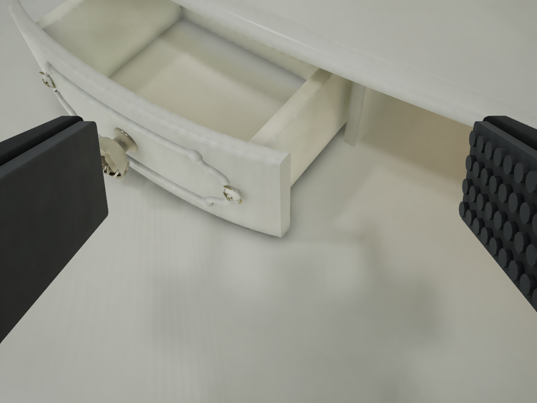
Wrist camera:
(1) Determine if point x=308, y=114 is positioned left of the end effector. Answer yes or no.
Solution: no
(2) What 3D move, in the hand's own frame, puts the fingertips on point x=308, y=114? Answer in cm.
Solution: 1.2 centimetres right, 2.0 centimetres down, 13.7 centimetres forward
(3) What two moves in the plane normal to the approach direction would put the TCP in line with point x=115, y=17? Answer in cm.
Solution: 10.3 centimetres left, 2.3 centimetres up
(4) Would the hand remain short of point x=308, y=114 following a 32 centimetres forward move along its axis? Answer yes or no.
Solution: no
